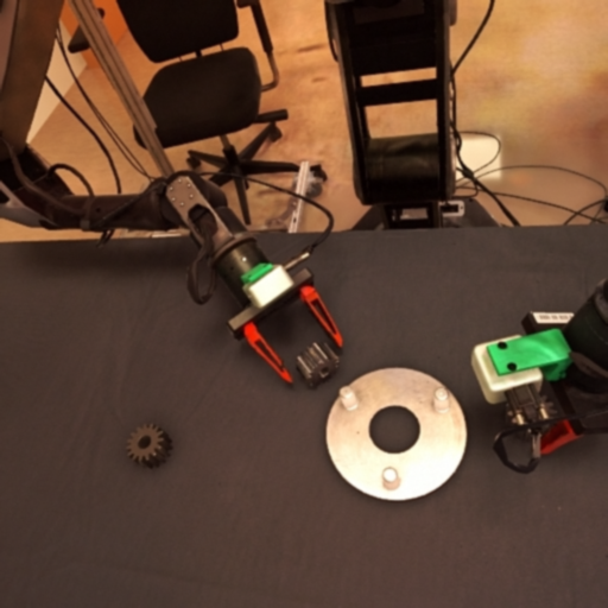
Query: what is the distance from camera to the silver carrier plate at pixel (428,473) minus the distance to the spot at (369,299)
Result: -14.2 centimeters
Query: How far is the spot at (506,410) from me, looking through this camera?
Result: 49.9 centimeters
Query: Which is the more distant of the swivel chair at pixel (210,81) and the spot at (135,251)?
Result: the swivel chair at pixel (210,81)
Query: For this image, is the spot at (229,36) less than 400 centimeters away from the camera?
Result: yes
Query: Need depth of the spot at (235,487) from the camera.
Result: 53.4 centimeters
